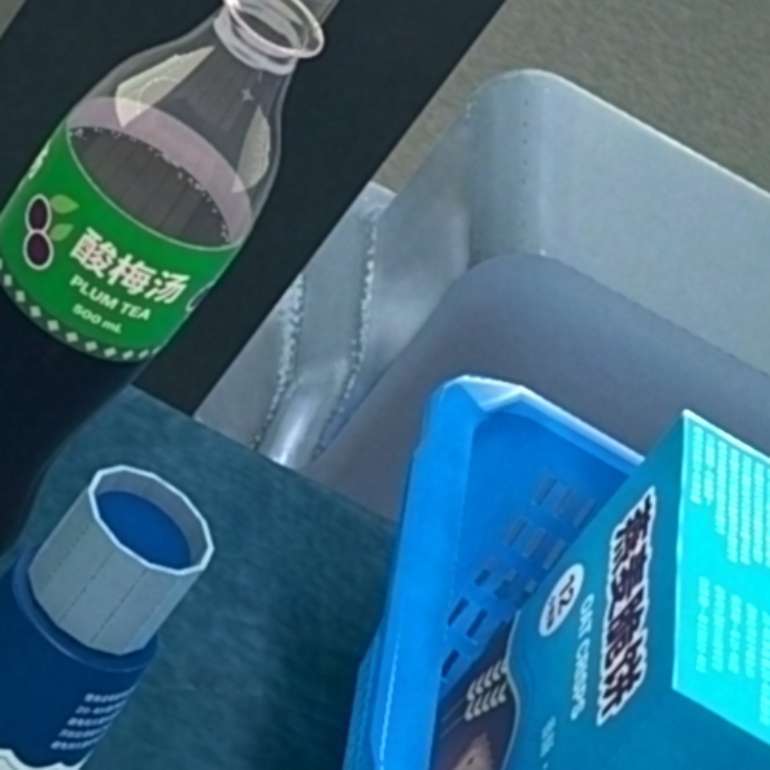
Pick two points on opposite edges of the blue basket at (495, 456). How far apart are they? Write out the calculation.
True size ≈ 12.4 cm
Opposite edges: (347, 738), (551, 403)
Apparent size = √((551 - 347)² + (738 - 403)²) = 392 px
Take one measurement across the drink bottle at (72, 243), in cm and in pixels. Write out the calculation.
True size ≈ 6.2 cm
Opposite edges: (10, 199), (184, 322)
Apparent size = √((184 - 10)² + (322 - 199)²) = 213 px
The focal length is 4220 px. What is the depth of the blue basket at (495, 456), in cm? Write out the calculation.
Distance = focal length × true size / apparent size = 4220 × 12.4 / 392 = 133.5 cm
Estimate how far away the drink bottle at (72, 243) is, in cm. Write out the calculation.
Distance = focal length × true size / apparent size = 4220 × 6.2 / 213 = 122.8 cm
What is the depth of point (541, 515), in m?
1.34
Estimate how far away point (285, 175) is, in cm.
151.4
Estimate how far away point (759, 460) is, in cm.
126.5
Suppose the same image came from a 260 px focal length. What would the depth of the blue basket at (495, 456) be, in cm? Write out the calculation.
Distance = focal length × true size / apparent size = 260 × 12.4 / 392 = 8.2 cm
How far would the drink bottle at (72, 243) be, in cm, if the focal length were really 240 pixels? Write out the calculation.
Distance = focal length × true size / apparent size = 240 × 6.2 / 213 = 7.0 cm
